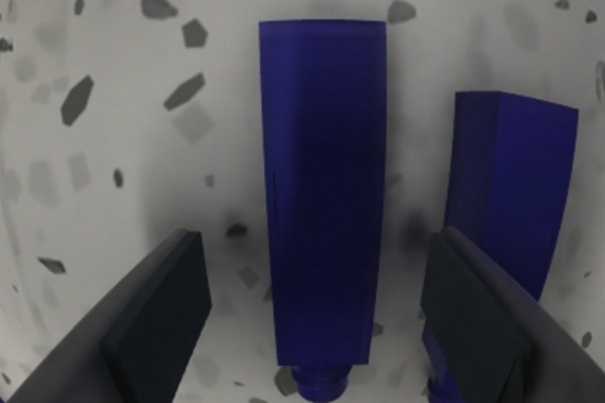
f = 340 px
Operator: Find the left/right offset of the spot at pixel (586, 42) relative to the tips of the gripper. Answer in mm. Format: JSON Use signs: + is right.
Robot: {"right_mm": 108}
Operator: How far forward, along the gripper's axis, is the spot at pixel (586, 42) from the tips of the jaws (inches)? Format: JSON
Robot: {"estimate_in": 1.5}
